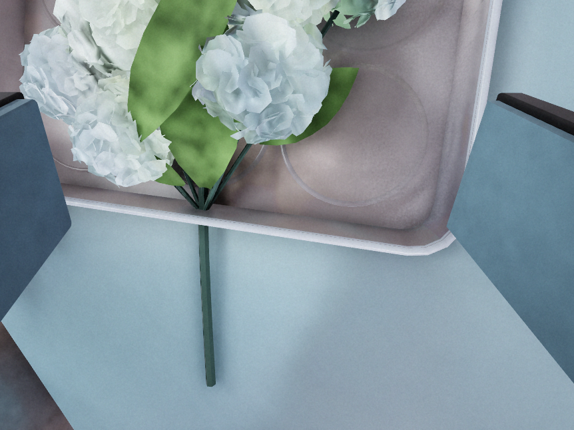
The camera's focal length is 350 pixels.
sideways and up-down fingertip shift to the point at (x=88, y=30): 86 millimeters to the left / 12 millimeters up
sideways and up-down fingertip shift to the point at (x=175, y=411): 55 millimeters to the left / 242 millimeters down
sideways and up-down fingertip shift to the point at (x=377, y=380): 81 millimeters to the right / 192 millimeters down
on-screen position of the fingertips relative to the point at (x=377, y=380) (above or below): above
